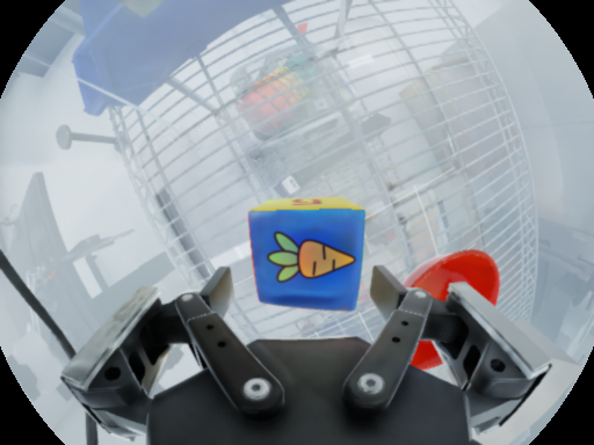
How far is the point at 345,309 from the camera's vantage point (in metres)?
0.154

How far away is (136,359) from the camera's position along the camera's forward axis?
0.185 feet

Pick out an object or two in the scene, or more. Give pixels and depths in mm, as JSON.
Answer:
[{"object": "colourful toy cube", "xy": [294, 274], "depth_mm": 147}]

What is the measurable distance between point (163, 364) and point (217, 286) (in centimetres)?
4.8

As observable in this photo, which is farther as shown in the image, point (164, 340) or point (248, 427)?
point (164, 340)

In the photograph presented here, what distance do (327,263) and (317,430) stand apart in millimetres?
115

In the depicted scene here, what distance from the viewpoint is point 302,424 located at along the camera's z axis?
3.3 centimetres

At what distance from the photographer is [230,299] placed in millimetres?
121

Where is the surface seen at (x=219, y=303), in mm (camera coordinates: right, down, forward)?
(-39, 41, 103)

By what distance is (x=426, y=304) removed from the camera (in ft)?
0.242

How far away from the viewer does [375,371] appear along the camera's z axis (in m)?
0.042

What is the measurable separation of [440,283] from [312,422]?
0.266 metres

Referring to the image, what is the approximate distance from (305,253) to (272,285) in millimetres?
35

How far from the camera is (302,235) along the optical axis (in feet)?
0.465

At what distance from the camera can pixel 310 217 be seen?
14.1 centimetres

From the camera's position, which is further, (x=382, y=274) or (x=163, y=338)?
(x=382, y=274)

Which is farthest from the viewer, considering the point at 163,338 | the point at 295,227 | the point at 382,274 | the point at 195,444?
the point at 295,227

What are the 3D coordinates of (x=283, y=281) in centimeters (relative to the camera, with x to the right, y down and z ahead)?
(-0.9, 4.1, 15.0)
